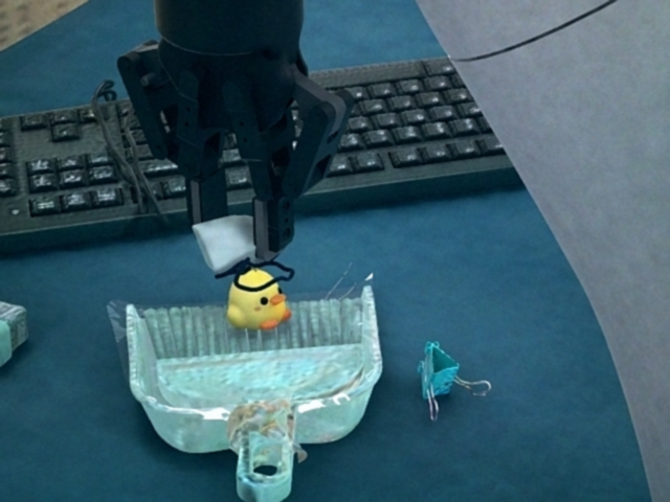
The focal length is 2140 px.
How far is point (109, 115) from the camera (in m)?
1.419
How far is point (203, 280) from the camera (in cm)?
129.4
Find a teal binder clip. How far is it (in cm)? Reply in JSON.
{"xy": [442, 380], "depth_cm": 118.1}
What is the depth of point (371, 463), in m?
1.153
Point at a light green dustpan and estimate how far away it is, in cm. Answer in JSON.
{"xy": [294, 380], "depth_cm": 116.7}
